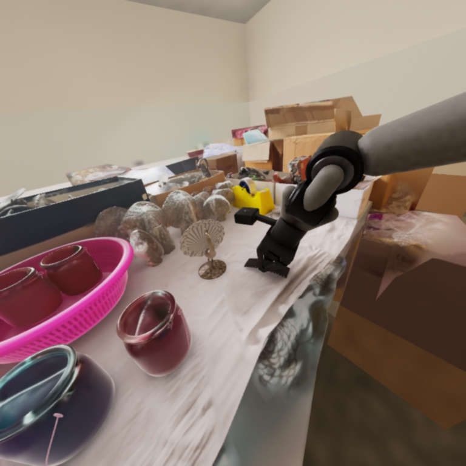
Question: How long is it, the red glass jar near (168, 338) in mm?
Answer: 117 mm

Question: For this photo, is the peacock ornament near (205, 236) or the plastic wrap near (428, 238) closer to the camera?
Answer: the peacock ornament

Question: The brown carton near (406, 301) is how far from the camera in mm?
Answer: 539 mm

Question: How far off is the blue glass jar near (70, 397) from the plastic wrap near (428, 238) in mm?
Answer: 788 mm

